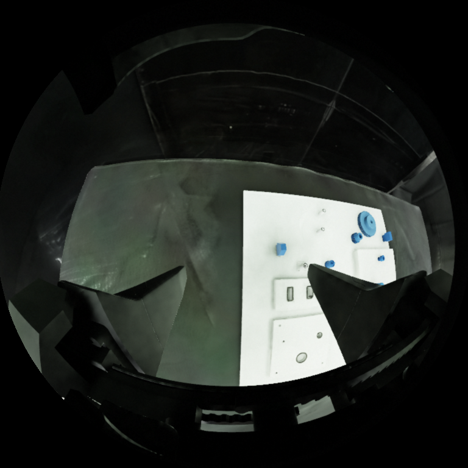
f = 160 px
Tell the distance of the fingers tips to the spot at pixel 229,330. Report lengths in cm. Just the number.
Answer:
17.6
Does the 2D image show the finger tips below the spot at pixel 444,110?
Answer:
yes
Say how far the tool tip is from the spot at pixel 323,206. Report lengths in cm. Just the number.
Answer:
27.2
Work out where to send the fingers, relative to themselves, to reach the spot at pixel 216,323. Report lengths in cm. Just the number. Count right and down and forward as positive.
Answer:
(-3.8, 14.5, 8.7)
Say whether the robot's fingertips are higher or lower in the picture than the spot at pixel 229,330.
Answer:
higher
